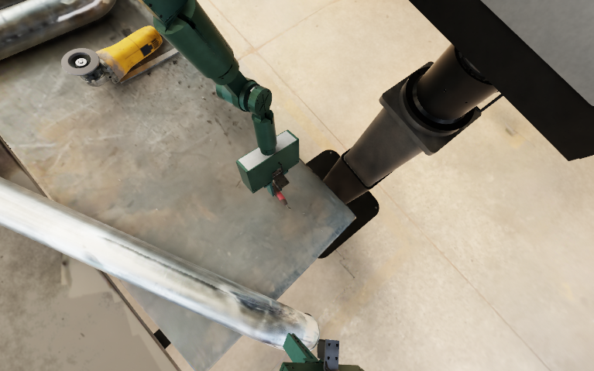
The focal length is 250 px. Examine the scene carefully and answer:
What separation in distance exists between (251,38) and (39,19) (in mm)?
1514

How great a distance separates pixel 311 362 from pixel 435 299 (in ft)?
5.446

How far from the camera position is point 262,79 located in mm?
1934

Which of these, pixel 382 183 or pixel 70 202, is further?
pixel 382 183

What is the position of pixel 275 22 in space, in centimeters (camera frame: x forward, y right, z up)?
(208.4, -18.1, 136.6)

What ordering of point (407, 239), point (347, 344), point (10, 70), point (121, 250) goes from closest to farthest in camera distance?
1. point (121, 250)
2. point (10, 70)
3. point (347, 344)
4. point (407, 239)

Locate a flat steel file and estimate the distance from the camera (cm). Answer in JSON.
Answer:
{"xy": [139, 69], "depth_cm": 81.1}

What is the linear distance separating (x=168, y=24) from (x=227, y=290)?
0.537 meters

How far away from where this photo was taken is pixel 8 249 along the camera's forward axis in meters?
0.649

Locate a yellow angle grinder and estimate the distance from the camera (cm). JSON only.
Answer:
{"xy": [76, 59], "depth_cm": 69.8}

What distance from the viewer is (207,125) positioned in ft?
2.595

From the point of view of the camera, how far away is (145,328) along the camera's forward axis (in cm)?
63.9

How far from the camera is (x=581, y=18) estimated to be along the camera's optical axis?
0.213m

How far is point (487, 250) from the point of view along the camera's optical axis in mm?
1772

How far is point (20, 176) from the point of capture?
698 mm

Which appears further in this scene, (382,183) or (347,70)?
(347,70)

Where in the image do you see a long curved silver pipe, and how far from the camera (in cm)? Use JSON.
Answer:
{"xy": [154, 279], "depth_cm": 57.7}

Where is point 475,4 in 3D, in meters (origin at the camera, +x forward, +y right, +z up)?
(0.270, 0.194, 0.197)

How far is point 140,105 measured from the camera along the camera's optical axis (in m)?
0.786

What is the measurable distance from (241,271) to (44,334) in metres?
0.491
